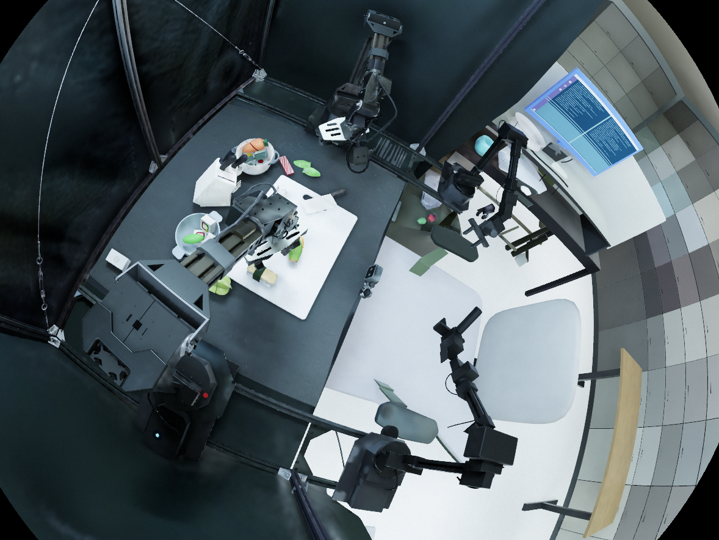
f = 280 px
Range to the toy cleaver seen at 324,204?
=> About 83.0 cm.
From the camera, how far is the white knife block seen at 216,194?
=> About 65.9 cm.
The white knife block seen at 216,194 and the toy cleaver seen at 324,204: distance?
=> About 32.1 cm.
